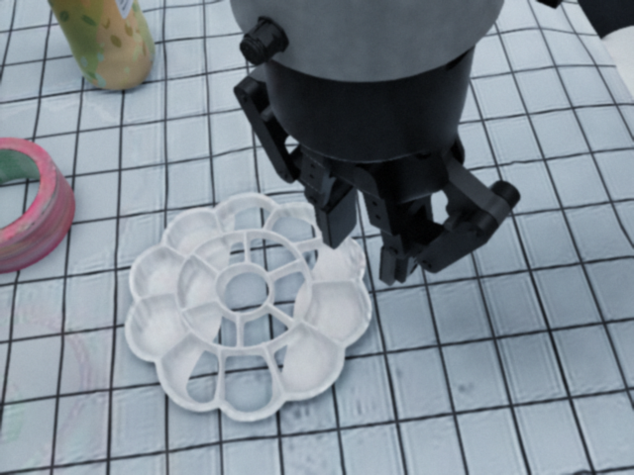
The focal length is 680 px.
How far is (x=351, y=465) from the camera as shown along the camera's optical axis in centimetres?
43.5

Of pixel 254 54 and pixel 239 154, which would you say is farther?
pixel 239 154

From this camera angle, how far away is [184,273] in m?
0.51

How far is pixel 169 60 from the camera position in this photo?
0.63 m

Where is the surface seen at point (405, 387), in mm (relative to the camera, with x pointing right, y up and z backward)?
(60, -102, -458)

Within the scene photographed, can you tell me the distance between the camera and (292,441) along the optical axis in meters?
0.45

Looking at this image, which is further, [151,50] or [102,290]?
[151,50]

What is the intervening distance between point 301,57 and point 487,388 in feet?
1.07

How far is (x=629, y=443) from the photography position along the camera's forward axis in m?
0.43

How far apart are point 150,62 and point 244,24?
441 mm

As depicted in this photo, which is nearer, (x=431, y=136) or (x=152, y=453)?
(x=431, y=136)

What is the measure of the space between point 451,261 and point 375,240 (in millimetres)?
232

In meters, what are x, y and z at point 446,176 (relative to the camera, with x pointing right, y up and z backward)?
(0.049, 0.023, -0.255)

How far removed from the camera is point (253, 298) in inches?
19.57

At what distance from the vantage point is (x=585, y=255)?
1.641 feet

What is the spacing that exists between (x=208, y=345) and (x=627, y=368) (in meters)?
0.29

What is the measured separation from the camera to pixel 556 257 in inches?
19.71
